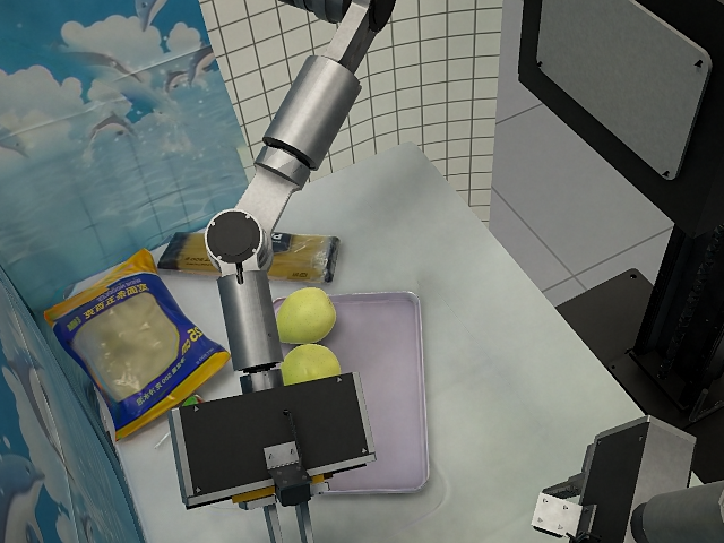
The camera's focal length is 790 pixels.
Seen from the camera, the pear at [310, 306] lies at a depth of 105.4 cm.
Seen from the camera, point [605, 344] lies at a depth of 154.1 cm.
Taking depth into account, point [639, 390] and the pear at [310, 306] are 72.3 cm apart.
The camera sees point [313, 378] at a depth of 99.2 cm.
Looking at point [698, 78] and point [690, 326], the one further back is point [690, 326].
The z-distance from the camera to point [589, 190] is 224.2 cm.
